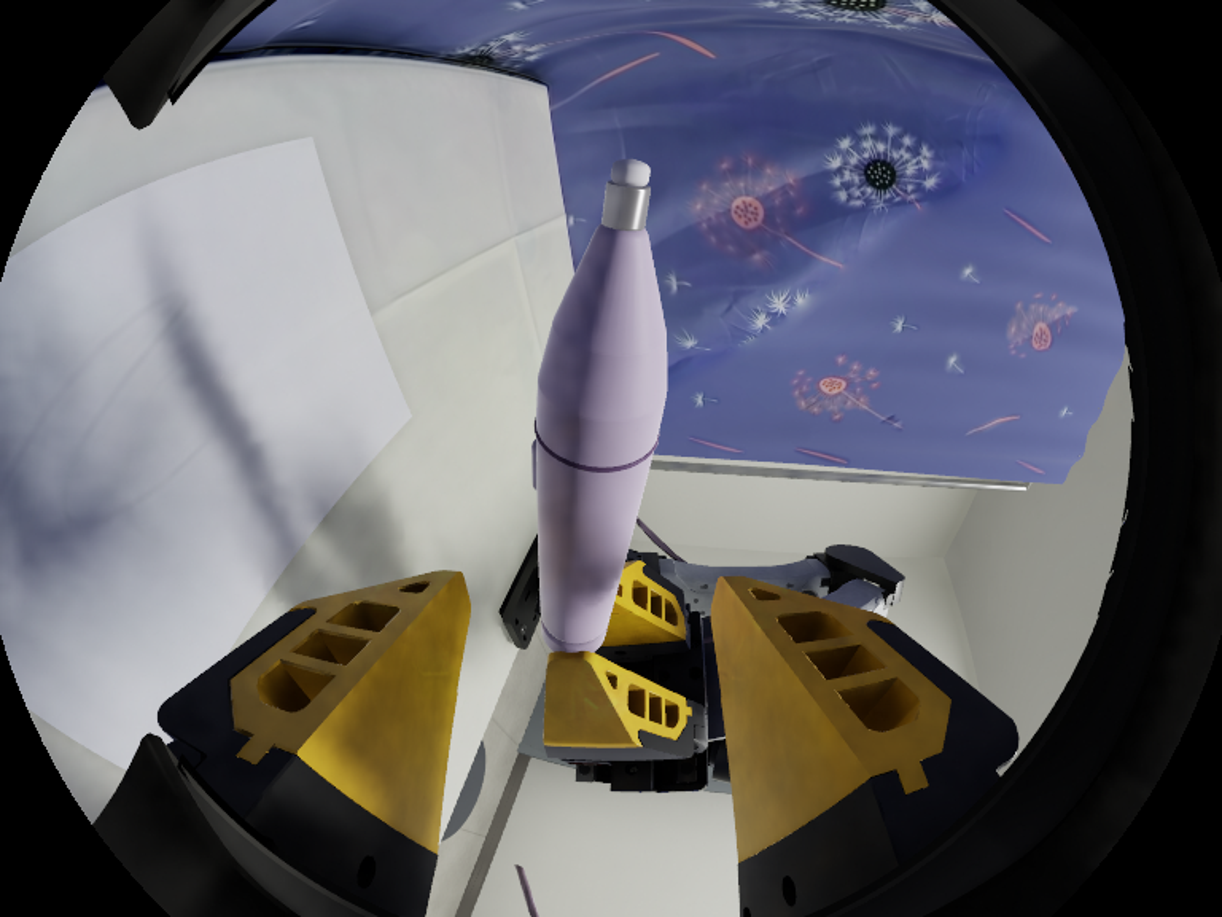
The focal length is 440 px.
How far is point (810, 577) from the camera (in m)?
0.438
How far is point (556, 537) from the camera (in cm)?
8.6
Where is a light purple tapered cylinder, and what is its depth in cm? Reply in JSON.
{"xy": [579, 530], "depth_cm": 8.2}
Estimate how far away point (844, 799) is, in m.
0.035
